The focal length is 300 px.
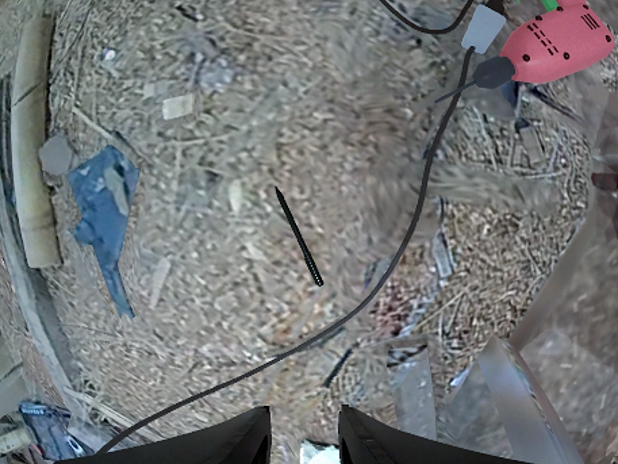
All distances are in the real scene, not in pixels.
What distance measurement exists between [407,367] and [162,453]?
1.107 feet

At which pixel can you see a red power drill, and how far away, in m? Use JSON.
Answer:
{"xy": [567, 34], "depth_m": 0.192}

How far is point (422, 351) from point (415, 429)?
0.117 m

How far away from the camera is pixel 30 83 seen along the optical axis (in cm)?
38.7

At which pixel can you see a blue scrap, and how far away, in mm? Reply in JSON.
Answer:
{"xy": [103, 223], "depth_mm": 443}

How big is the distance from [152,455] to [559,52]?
39.8 cm

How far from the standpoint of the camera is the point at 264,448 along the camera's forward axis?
80 millimetres

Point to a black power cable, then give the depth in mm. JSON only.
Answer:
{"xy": [106, 447], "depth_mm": 171}

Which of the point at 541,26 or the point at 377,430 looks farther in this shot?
the point at 541,26

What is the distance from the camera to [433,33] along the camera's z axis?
286 mm

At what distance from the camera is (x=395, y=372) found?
32.4 centimetres

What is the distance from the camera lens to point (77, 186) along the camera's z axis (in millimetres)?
447

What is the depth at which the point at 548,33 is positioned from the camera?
0.660ft

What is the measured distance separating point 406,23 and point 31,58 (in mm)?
701

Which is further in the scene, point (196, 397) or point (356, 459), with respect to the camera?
point (196, 397)

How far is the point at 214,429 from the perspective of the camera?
0.059 meters

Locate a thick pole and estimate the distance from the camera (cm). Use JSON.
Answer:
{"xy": [27, 125], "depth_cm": 40.2}

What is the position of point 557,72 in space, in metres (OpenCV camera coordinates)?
(0.260, -0.178, 0.216)

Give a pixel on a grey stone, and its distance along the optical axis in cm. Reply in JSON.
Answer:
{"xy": [61, 158], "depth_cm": 43.6}

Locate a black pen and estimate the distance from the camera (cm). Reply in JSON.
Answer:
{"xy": [307, 257], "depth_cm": 36.6}

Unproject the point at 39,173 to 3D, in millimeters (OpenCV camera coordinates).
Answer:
(-545, -137, 443)

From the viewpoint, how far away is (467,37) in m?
0.259

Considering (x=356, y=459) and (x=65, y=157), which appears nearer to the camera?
(x=356, y=459)
